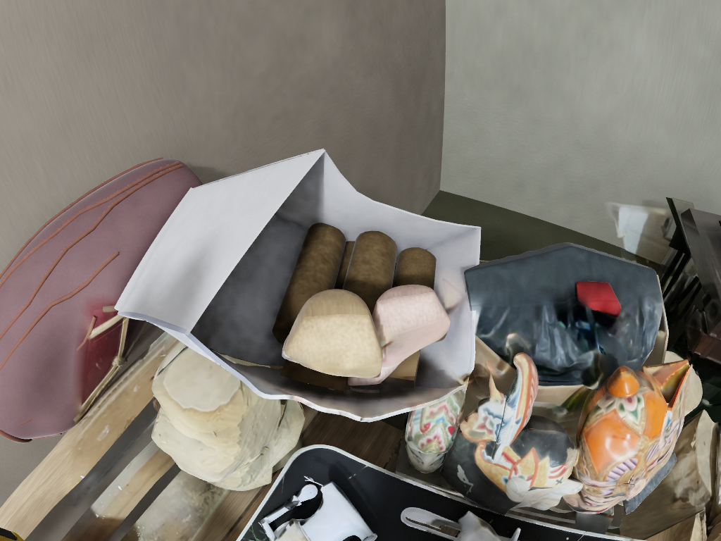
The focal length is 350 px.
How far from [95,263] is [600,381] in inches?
26.82

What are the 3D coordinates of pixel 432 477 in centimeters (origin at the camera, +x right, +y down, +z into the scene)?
(11.3, 32.5, 46.6)

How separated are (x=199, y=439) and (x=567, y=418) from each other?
1.561 feet

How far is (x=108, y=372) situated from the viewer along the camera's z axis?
437mm

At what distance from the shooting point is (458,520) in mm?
317

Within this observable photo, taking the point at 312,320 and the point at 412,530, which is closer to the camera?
the point at 312,320

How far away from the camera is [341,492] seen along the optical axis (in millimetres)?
325

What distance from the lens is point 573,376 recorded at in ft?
1.076

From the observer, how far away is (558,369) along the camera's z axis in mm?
328

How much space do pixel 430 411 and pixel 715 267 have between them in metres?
1.236

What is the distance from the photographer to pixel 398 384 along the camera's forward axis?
0.402 m

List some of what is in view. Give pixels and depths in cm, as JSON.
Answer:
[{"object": "tan block", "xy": [349, 336], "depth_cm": 27.4}, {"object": "flat red polygon", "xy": [602, 292], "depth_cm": 34.5}]

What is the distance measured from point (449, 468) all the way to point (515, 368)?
0.146m

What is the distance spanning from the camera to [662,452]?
24.6 cm

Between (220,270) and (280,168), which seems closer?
(220,270)

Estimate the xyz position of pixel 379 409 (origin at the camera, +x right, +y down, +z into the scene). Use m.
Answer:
(0.016, 0.120, 0.282)

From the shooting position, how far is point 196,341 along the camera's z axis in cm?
21.0

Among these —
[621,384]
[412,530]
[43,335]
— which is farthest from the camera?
[43,335]
